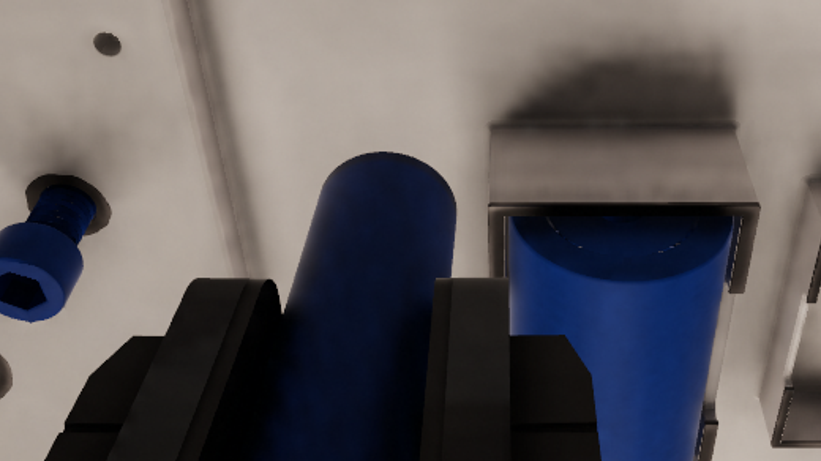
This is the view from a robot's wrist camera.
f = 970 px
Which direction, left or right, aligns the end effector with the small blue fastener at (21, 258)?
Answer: Left.
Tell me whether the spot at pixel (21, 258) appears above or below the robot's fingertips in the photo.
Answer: Above.
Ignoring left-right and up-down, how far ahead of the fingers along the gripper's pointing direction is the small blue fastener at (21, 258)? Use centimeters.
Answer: 4.3cm.
